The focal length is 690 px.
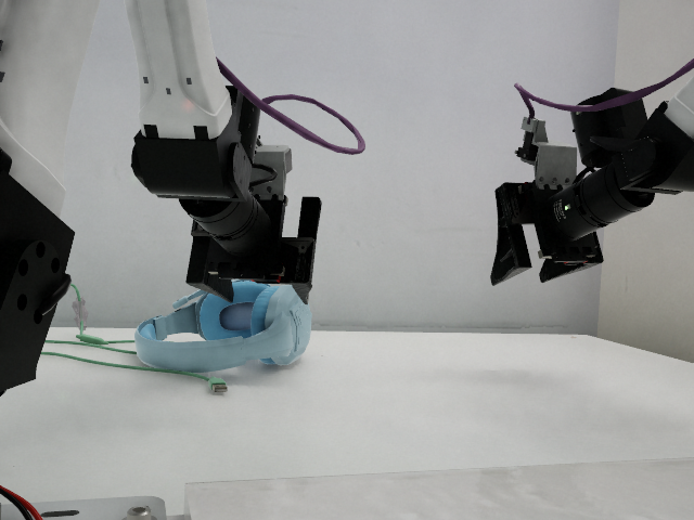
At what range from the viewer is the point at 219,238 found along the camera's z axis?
0.666m

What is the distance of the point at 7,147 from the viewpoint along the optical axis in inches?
10.91

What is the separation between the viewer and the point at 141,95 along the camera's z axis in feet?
1.698

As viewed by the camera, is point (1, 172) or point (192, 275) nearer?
point (1, 172)

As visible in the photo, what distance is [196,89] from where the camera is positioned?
1.666 feet

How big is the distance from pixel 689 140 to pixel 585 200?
0.134 metres

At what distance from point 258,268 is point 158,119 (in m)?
0.223

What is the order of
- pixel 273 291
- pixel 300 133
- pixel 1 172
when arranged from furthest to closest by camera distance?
pixel 273 291, pixel 300 133, pixel 1 172

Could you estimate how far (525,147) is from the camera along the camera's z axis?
818 mm

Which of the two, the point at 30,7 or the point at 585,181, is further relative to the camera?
the point at 585,181

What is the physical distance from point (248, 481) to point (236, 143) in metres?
0.297

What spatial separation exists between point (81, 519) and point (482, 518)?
0.180 meters

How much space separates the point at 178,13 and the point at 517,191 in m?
0.463

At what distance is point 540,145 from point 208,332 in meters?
0.458

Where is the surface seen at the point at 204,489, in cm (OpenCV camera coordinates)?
(-7.0, 11.3, 34.0)

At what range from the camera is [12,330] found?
26.4cm

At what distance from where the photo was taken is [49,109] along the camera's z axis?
312 millimetres

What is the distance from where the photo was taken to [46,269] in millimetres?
285

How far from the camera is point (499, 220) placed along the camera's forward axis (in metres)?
0.808

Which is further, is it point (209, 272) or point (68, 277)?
point (209, 272)

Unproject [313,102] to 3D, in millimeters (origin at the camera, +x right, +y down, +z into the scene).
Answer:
(-34, -163, 716)

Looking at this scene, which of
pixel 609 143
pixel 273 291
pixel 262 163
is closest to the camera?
pixel 609 143

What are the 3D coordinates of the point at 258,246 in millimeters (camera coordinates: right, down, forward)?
(-89, -14, 701)
